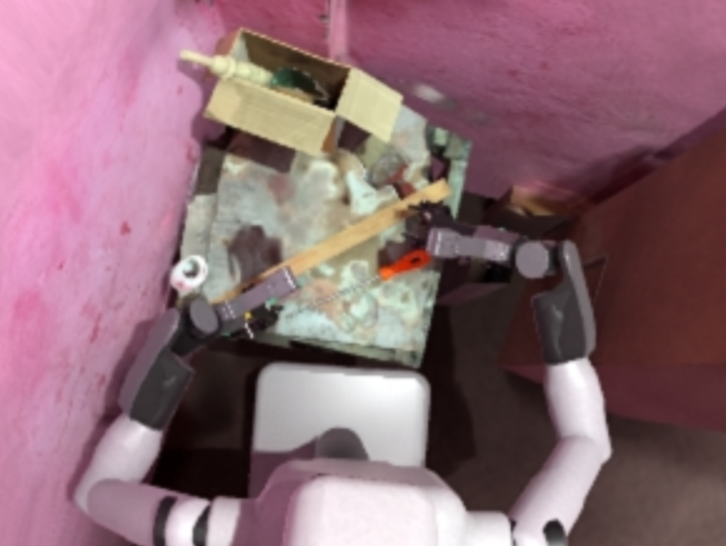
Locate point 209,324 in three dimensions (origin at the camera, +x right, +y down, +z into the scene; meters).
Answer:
(-0.242, 0.082, 0.993)

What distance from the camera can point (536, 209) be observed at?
1.728 metres

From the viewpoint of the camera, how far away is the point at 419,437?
172.5 cm

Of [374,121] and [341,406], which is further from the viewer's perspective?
[341,406]

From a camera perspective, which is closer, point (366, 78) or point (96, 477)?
point (96, 477)

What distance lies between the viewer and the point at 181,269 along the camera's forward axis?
48.07 inches

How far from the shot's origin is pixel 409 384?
1742 mm

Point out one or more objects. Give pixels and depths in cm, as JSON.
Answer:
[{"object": "cardboard box", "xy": [234, 103], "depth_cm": 108.0}, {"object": "brown block", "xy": [514, 216], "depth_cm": 182.0}]

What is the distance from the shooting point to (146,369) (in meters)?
0.946

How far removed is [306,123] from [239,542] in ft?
2.252

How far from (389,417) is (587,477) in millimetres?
868

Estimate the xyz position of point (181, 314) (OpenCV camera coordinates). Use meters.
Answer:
(-0.281, 0.065, 0.971)

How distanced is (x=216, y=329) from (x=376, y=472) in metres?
0.366

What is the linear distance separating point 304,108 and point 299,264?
12.73 inches

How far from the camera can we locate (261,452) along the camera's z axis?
1693 millimetres

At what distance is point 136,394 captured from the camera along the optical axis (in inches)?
37.16

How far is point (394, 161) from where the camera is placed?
1.307 meters

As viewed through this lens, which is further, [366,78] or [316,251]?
[316,251]
